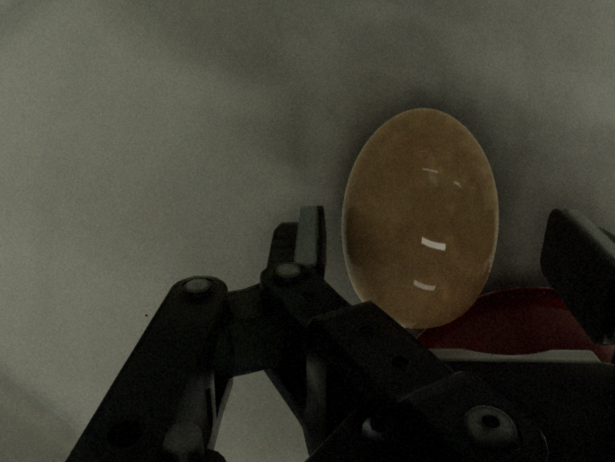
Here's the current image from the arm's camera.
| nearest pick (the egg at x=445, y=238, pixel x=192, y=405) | pixel x=192, y=405 |
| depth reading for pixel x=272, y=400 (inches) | 8.7 |
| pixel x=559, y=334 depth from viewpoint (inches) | 6.8 |
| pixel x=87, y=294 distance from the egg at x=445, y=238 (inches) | 5.1 |
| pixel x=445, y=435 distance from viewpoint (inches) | 2.7 |
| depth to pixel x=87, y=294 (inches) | 7.8 |
